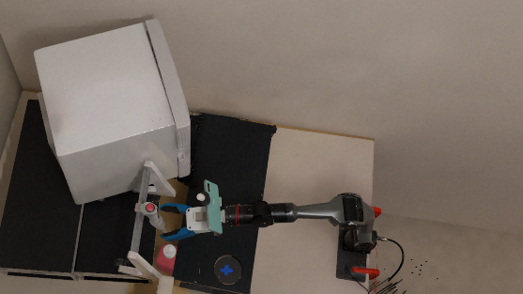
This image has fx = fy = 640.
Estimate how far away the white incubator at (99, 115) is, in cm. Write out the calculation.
Actual size ~ 41.2 cm
Endpoints: (45, 130), (183, 93)
Size in the image = sqrt((183 - 45)**2 + (130 - 93)**2) = 143 px
Depth = focal length * actual size / size in the image = 640 * 41.2 / 143 = 184.4 cm
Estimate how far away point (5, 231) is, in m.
2.063
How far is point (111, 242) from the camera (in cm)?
205.1
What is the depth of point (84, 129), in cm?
170.6
